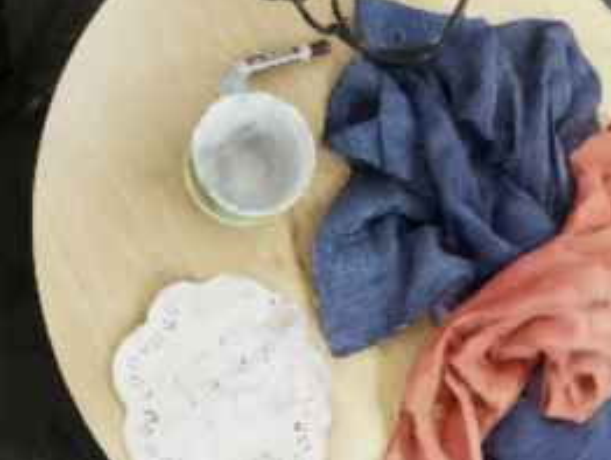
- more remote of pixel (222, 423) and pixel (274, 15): Pixel (274, 15)
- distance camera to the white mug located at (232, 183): 74.9 centimetres
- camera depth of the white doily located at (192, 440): 67.7 centimetres
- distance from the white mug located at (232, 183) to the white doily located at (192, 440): 26.0 centimetres
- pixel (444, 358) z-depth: 76.9 centimetres
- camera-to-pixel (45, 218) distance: 68.7 centimetres
